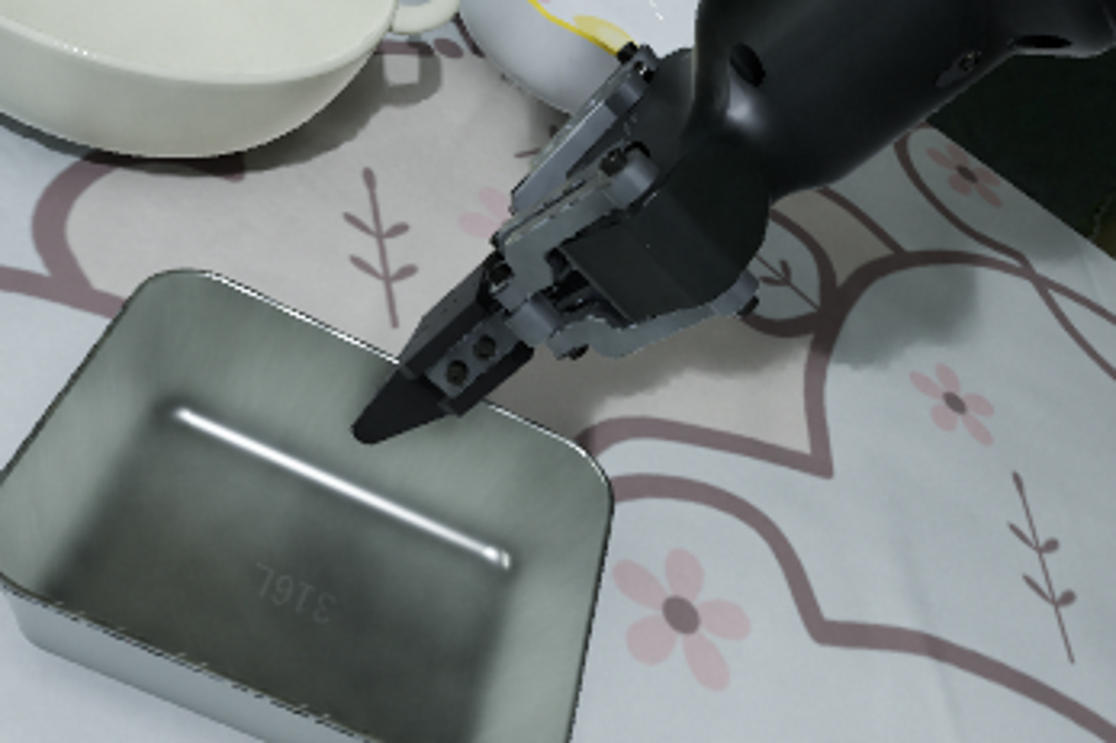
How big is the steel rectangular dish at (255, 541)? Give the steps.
Real size ≈ 13.5 cm
Opposite edges: (35, 422), (588, 651)
Apparent size = sqrt((588 - 35)^2 + (651 - 422)^2) = 599 px
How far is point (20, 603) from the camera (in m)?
0.21
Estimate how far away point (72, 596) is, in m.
0.26
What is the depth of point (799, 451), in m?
0.39
